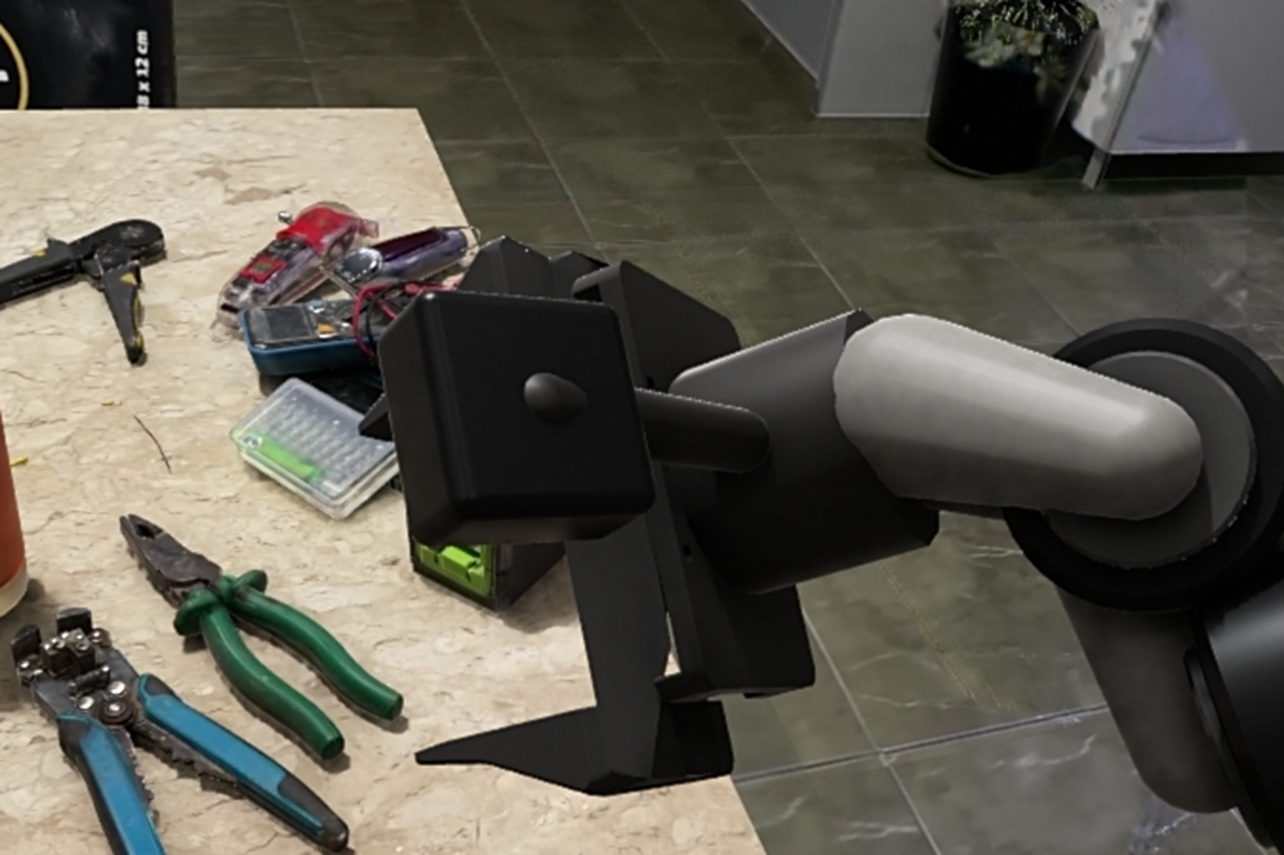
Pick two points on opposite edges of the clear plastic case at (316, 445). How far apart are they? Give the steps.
Real size ≈ 9.4 cm
Endpoints: (257, 406), (379, 487)
Apparent size = √((379 − 257)² + (487 − 406)²) = 146 px
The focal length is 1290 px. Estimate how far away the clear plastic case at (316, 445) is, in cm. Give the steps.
Depth = focal length × real size / apparent size = 1290 × 9.4 / 146 = 83.1 cm
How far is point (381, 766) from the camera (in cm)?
65.7
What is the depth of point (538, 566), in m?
0.76
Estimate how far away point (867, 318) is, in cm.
30.2
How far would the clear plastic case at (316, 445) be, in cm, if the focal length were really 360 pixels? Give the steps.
Depth = focal length × real size / apparent size = 360 × 9.4 / 146 = 23.2 cm
